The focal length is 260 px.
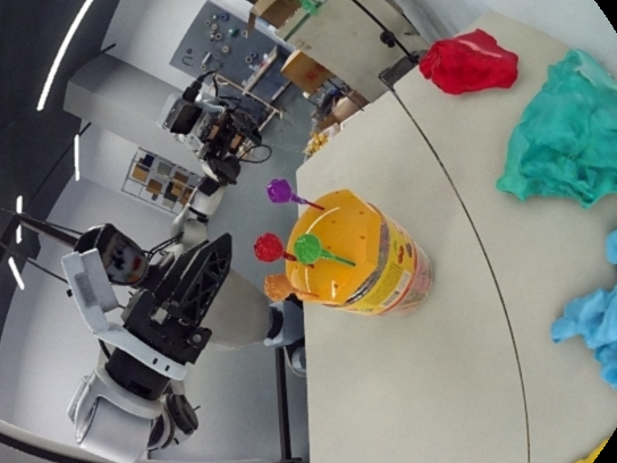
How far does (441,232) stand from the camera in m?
0.411

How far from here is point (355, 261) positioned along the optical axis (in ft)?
0.883

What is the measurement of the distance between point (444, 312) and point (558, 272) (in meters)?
0.187

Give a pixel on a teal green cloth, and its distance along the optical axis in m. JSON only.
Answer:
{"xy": [560, 152], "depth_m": 0.229}

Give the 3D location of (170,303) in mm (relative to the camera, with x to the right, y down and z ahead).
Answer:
(-88, 47, 149)

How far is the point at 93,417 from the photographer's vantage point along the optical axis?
9.6 cm

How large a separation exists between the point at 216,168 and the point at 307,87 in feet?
4.368

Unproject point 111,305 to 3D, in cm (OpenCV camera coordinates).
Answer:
(-12.4, 4.8, 12.9)

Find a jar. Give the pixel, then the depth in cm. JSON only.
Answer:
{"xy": [400, 270], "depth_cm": 31.1}

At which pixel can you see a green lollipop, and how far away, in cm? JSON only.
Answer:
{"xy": [304, 250], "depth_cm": 22.8}

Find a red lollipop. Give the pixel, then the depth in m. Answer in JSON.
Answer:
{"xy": [269, 245], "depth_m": 0.243}

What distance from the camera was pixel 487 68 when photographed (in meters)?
0.368

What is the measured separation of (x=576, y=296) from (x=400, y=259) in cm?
26.2

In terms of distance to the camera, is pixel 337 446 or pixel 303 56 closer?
pixel 337 446

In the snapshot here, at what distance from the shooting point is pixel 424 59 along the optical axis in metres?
0.516

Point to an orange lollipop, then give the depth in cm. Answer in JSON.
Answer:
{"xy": [282, 288], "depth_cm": 24.2}

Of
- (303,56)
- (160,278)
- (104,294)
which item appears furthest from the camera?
(303,56)

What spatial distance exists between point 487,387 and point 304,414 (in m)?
1.478

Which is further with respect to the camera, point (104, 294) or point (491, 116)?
point (491, 116)

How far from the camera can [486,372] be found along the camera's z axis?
268mm

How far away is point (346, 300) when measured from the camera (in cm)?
28.9

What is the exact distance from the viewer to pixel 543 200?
281 mm

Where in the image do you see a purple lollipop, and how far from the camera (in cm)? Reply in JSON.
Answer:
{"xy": [277, 195], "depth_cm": 26.6}
